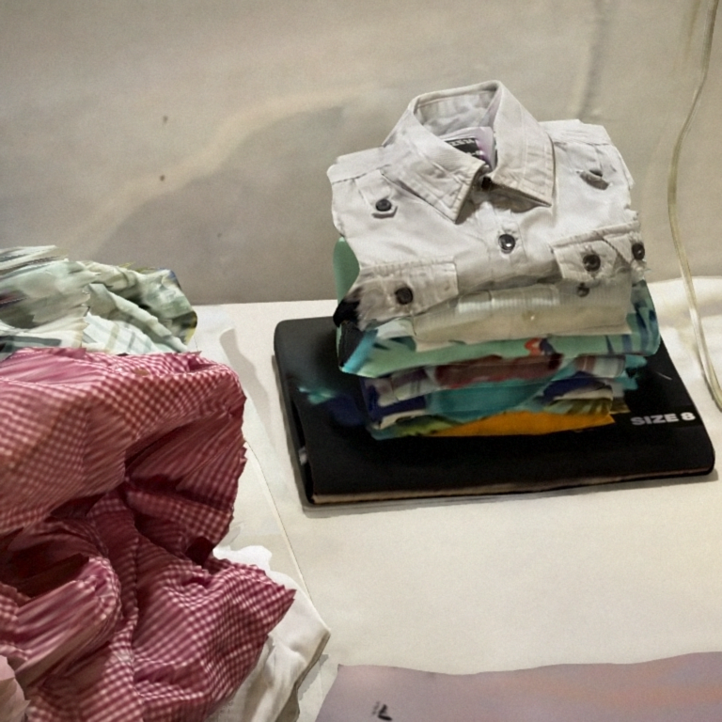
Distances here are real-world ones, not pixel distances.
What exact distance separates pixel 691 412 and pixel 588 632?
0.25 m

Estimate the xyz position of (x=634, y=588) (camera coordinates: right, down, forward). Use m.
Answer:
(0.194, 0.161, 1.455)

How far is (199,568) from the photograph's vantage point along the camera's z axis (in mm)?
1171

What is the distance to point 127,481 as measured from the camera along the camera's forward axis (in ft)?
4.01

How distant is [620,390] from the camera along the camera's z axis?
160.2cm

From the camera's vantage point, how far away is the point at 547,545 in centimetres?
149.0

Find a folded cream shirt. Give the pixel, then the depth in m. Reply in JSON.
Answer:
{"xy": [525, 316], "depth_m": 1.492}

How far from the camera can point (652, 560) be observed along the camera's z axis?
4.860 feet

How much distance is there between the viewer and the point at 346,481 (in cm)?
150.1

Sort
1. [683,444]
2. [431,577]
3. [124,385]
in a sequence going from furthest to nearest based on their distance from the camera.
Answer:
[683,444], [431,577], [124,385]

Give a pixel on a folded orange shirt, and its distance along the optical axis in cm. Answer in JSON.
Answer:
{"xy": [529, 416], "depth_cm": 154.7}

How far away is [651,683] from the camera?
1365mm

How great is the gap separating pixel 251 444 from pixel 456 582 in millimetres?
219

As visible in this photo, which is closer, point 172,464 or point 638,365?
point 172,464

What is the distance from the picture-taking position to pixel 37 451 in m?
1.11

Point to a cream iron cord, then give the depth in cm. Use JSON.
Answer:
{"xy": [705, 352], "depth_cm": 165.8}

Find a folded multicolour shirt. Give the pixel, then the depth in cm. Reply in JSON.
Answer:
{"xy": [420, 384], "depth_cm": 151.0}

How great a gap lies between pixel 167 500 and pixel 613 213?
1.515ft

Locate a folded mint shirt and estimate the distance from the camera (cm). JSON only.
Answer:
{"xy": [385, 356], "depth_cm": 149.7}

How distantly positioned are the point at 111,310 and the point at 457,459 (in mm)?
331

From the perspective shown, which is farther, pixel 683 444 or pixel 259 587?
pixel 683 444

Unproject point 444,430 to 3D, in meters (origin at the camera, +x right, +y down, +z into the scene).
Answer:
(0.063, 0.052, 1.542)
